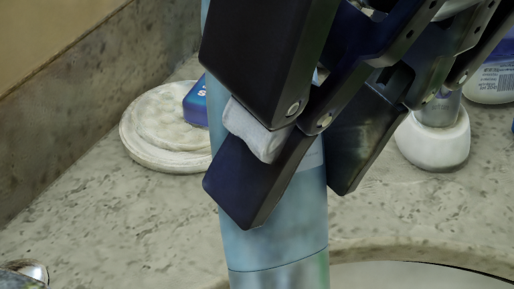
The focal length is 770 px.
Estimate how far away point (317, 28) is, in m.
0.16
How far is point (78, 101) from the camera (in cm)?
48.3
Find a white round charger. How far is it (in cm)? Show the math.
Location: (437, 148)
Edge pixels: (397, 146), (470, 134)
Size in pixels = √((470 - 397)² + (146 - 134)²) = 74 px
Physical size ≈ 4.7 cm
Distance from the camera = focal length × physical size / size in pixels = 770 × 4.7 / 74 = 48.9 cm
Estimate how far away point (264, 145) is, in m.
0.20
